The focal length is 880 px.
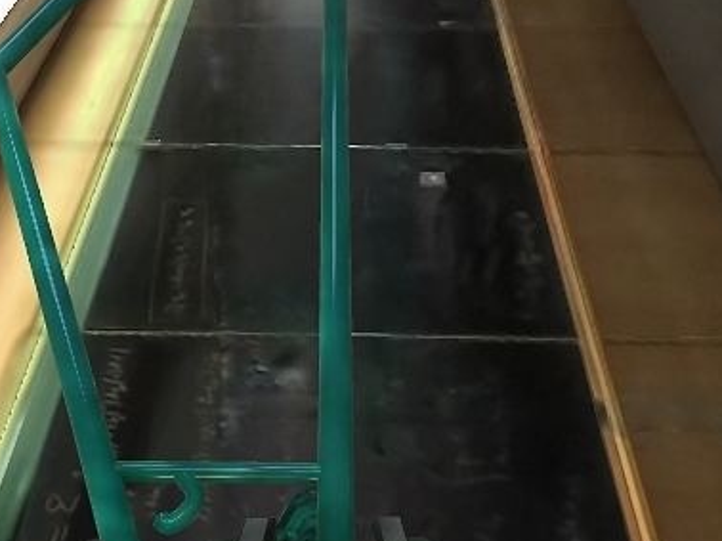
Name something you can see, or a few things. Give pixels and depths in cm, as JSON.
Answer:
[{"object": "green hanger", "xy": [16, 157], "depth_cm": 26.7}]

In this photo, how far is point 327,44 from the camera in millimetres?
304

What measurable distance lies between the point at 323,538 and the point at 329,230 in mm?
91

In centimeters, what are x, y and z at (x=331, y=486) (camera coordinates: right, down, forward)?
(-0.7, 5.0, 20.3)

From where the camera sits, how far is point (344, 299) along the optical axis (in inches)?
9.35

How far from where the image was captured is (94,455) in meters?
0.206

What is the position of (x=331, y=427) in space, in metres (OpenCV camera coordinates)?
(-0.007, 0.038, 0.212)

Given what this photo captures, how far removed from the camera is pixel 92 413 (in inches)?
8.41

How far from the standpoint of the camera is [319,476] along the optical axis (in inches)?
8.12

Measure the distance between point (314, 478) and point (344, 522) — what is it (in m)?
0.014

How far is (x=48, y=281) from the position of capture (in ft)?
0.780

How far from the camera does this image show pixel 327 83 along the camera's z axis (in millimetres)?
292

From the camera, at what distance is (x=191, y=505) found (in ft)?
0.659
